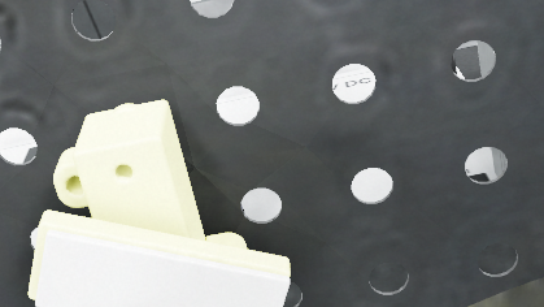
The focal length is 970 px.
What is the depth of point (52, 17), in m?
0.127
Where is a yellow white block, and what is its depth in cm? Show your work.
Position in the image: (212, 284)
Edge pixels: (34, 256), (282, 304)
Apparent size = sqrt((282 - 34)^2 + (304 - 256)^2) = 253 px
Actual size: about 3.2 cm
Depth = focal length * actual size / apparent size = 970 * 3.2 / 253 = 12.3 cm
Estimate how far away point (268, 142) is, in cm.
13.4
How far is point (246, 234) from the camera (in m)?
0.141
